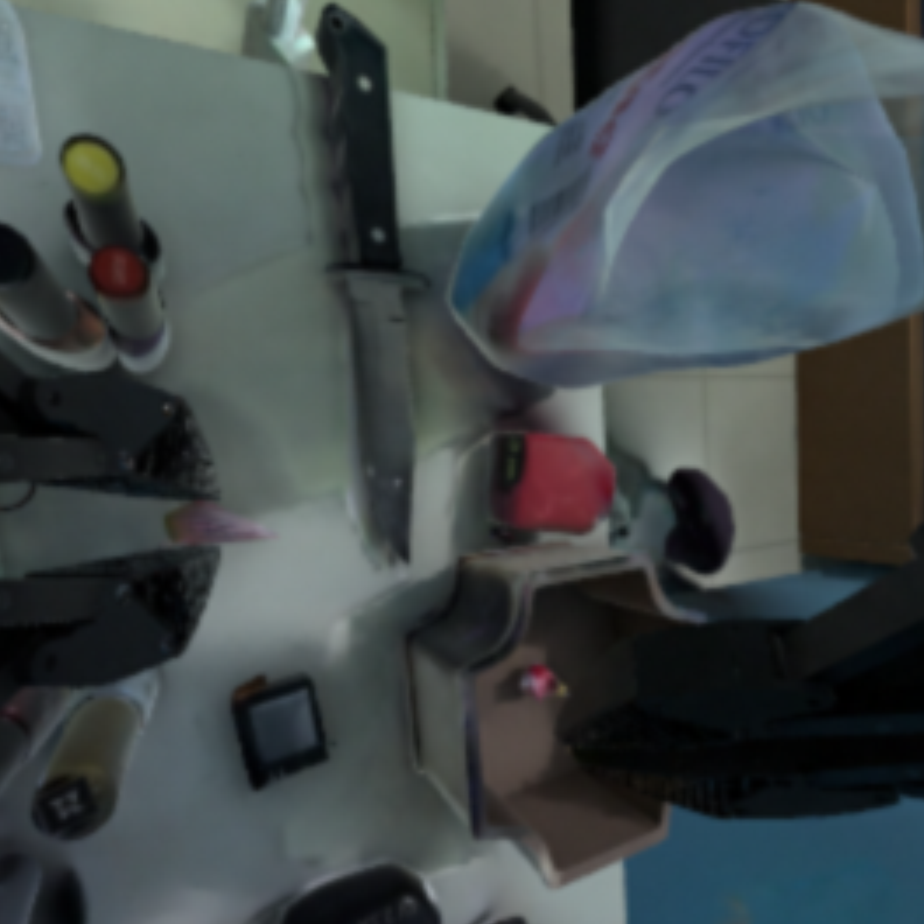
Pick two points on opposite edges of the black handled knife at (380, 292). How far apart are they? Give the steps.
Physical span ≈ 19.8 cm
Edges: (328, 4), (412, 469)
Span in the image = √((412 - 328)² + (469 - 4)²) = 473 px
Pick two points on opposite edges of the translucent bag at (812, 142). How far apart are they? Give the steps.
Physical span ≈ 8.5 cm
Edges: (776, 3), (862, 331)
Span in the image = √((862 - 776)² + (331 - 3)²) = 339 px
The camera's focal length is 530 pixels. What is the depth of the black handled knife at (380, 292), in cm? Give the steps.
Distance from the camera = focal length · physical span / span in the image = 530 · 19.8 / 473 = 22.2 cm
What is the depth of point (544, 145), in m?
0.199
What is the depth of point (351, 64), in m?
0.226
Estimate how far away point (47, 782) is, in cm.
12.7
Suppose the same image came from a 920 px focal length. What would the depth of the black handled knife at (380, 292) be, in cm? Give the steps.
Distance from the camera = focal length · physical span / span in the image = 920 · 19.8 / 473 = 38.5 cm
